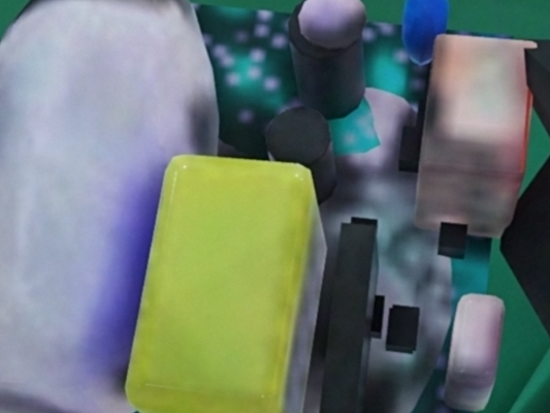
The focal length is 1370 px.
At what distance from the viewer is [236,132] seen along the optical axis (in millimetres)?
136

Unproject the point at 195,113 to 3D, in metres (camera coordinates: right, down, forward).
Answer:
(-0.007, -0.008, 0.122)

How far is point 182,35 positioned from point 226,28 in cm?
1.9

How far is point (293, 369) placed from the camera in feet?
0.374

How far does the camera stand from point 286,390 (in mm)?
111

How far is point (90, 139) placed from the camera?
0.116 m

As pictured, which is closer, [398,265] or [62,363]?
[62,363]

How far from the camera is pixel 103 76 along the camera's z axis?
0.117 m

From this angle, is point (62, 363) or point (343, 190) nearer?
point (62, 363)

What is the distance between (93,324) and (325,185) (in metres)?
0.030

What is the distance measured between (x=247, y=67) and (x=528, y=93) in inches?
1.25

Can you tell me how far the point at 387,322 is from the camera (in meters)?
0.128

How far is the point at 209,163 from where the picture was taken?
0.113 m

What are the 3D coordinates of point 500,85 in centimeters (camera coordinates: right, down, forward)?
(2.0, -1.0, 12.0)

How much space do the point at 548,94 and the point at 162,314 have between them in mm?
36

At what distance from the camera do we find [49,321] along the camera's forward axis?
0.359ft
